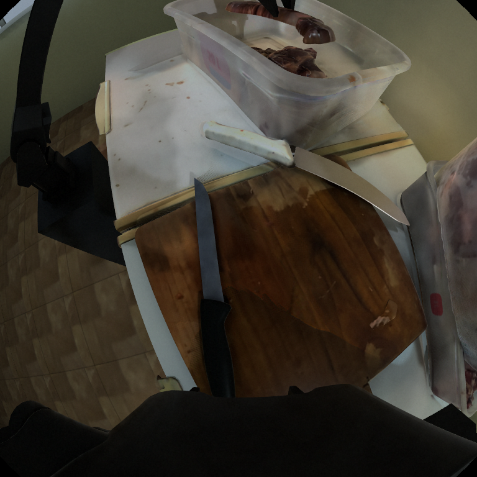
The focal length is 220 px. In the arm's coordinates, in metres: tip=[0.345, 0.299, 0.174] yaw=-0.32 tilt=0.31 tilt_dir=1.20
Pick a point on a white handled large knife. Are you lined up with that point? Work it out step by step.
White handled large knife: pixel (256, 144)
Going straight down, the gripper lands at: (240, 356)
Gap right in the image ≈ 0.020 m
Gap up in the image ≈ 0.256 m
Image right, in the arm's axes = (cos(yaw), sin(yaw)) = (cos(-0.32), sin(-0.32)) = (0.949, -0.315)
Image up, in the arm's axes = (-sin(yaw), cos(yaw)) = (0.315, 0.949)
Move = gap right × image right + gap up × image up = 0.020 × (0.949, -0.315) + 0.256 × (0.315, 0.949) = (0.100, 0.237) m
New position = tip + move = (0.345, 0.299) + (0.100, 0.237) = (0.445, 0.536) m
Distance to move = √(0.100² + 0.237²) = 0.257 m
Lined up (within 0.02 m)? 0.257 ≥ 0.02, so no
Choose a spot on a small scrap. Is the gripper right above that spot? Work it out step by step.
Small scrap: pixel (387, 311)
Going straight down, the gripper lands at: (240, 356)
Gap right in the image ≈ 0.183 m
Gap up in the image ≈ 0.036 m
Image right, in the arm's axes = (cos(yaw), sin(yaw)) = (cos(-0.32), sin(-0.32)) = (0.949, -0.315)
Image up, in the arm's axes = (-sin(yaw), cos(yaw)) = (0.315, 0.949)
Move = gap right × image right + gap up × image up = 0.183 × (0.949, -0.315) + 0.036 × (0.315, 0.949) = (0.185, -0.023) m
New position = tip + move = (0.345, 0.299) + (0.185, -0.023) = (0.530, 0.276) m
Distance to move = √(0.185² + (-0.023)²) = 0.186 m
Lined up (within 0.02 m)? 0.186 ≥ 0.02, so no
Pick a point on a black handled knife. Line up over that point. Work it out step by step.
Black handled knife: pixel (215, 322)
Going straight down, the gripper lands at: (240, 356)
Gap right in the image ≈ -0.026 m
Gap up in the image ≈ 0.040 m
Image right, in the arm's axes = (cos(yaw), sin(yaw)) = (cos(-0.32), sin(-0.32)) = (0.949, -0.315)
Image up, in the arm's axes = (-sin(yaw), cos(yaw)) = (0.315, 0.949)
Move = gap right × image right + gap up × image up = -0.026 × (0.949, -0.315) + 0.040 × (0.315, 0.949) = (-0.012, 0.046) m
New position = tip + move = (0.345, 0.299) + (-0.012, 0.046) = (0.333, 0.345) m
Distance to move = √((-0.012)² + 0.046²) = 0.048 m
Lined up already (within 0.02 m)? 0.048 ≥ 0.02, so no
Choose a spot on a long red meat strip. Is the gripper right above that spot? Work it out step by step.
Long red meat strip: pixel (305, 26)
Going straight down, the gripper lands at: (240, 356)
Gap right in the image ≈ 0.084 m
Gap up in the image ≈ 0.384 m
Image right, in the arm's axes = (cos(yaw), sin(yaw)) = (cos(-0.32), sin(-0.32)) = (0.949, -0.315)
Image up, in the arm's axes = (-sin(yaw), cos(yaw)) = (0.315, 0.949)
Move = gap right × image right + gap up × image up = 0.084 × (0.949, -0.315) + 0.384 × (0.315, 0.949) = (0.201, 0.338) m
New position = tip + move = (0.345, 0.299) + (0.201, 0.338) = (0.546, 0.637) m
Distance to move = √(0.201² + 0.338²) = 0.393 m
Lined up (within 0.02 m)? 0.393 ≥ 0.02, so no
